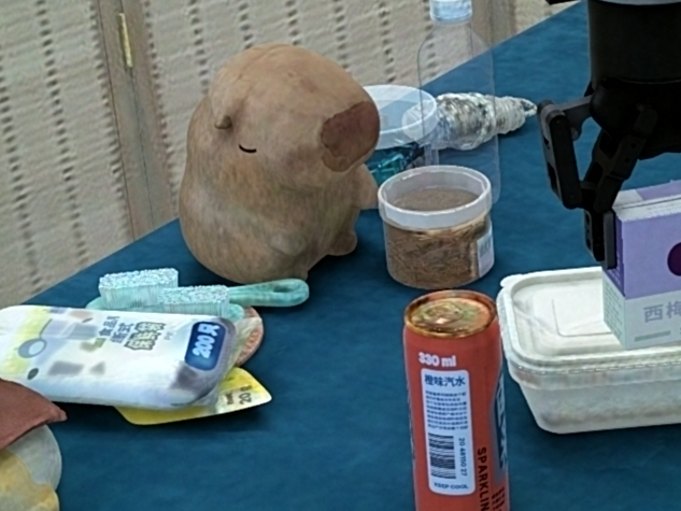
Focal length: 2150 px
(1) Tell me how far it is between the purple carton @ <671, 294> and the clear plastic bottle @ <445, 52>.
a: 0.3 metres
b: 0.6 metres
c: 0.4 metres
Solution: c
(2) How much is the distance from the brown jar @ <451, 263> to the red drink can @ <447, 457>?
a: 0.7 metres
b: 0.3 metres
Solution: b
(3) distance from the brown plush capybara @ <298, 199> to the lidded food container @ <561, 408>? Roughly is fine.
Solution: 0.3 metres
